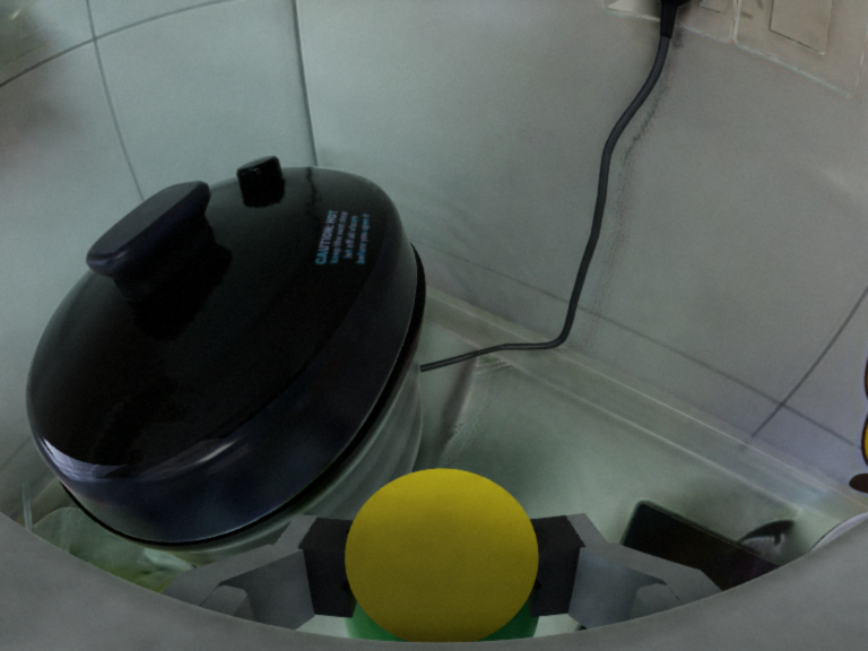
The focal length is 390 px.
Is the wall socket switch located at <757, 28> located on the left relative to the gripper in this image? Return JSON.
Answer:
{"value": false}
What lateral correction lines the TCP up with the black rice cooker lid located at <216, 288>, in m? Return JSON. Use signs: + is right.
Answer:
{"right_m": -0.109}
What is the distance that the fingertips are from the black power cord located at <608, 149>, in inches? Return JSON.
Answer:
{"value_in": 9.5}
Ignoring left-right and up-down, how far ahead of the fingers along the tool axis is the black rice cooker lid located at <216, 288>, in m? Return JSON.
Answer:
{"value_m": 0.087}
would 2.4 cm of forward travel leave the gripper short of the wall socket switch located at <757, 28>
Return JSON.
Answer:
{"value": true}
